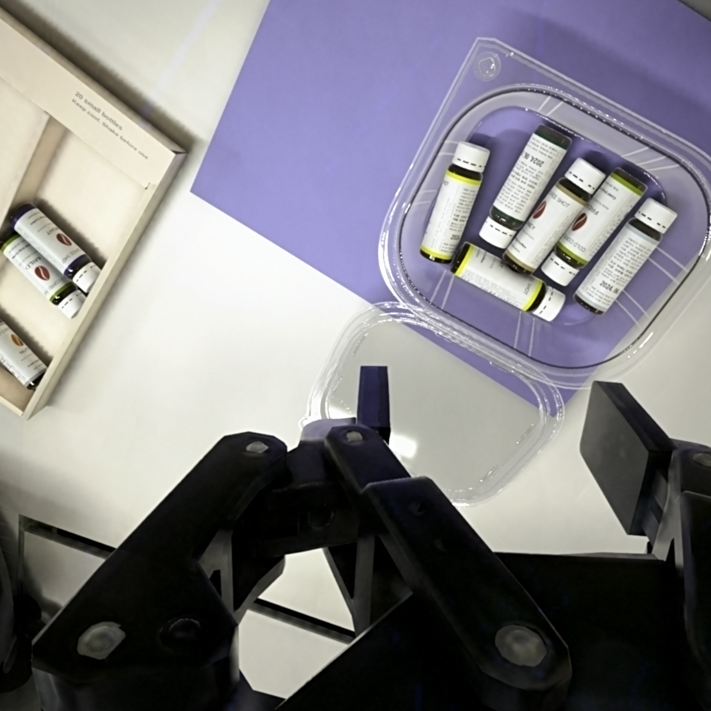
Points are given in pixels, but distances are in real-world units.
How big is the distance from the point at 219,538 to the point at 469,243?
369 mm

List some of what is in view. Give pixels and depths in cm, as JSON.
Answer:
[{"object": "white bottle", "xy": [529, 174], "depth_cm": 40.1}]

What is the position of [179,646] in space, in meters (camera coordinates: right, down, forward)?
(-0.021, 0.034, 0.075)

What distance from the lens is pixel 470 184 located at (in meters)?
0.412

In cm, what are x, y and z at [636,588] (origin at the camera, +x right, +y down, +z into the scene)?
(4.1, 3.4, 9.2)

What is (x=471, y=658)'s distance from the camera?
0.235ft

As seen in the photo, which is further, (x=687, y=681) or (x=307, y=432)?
(x=307, y=432)

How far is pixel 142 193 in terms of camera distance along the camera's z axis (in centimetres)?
48.4

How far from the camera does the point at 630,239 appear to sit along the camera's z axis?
1.333ft

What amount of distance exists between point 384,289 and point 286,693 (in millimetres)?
458

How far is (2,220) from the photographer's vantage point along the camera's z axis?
19.17 inches

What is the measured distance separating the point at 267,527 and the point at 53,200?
0.466 metres

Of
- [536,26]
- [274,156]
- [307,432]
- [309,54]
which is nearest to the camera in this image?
[307,432]

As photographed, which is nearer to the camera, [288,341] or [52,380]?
[288,341]

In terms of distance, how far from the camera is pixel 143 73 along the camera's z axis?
450 millimetres

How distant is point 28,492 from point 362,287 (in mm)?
410

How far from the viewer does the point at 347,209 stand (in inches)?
18.00

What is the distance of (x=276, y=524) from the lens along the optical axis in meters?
0.121
